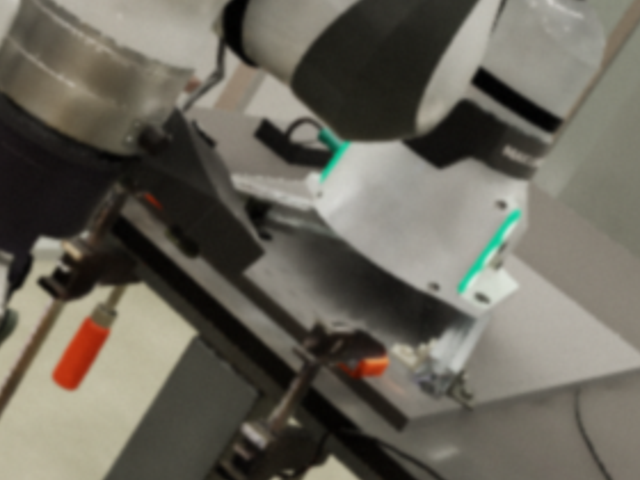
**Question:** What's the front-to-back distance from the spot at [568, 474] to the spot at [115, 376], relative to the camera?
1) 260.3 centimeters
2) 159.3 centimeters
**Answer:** 2

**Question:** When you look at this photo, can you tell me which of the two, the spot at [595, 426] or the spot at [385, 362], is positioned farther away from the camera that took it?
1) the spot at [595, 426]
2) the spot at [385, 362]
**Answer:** 1

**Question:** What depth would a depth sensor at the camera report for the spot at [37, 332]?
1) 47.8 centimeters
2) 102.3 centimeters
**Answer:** 2

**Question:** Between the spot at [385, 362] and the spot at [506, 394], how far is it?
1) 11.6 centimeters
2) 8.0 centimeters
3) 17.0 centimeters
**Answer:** 3

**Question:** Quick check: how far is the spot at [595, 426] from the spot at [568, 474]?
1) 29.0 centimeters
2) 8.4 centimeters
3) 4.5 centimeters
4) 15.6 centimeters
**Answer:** 4

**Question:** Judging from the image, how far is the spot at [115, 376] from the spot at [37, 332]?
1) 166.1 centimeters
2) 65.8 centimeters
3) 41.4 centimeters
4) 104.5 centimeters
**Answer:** 1

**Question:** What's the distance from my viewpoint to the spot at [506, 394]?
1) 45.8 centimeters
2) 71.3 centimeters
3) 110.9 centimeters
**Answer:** 3

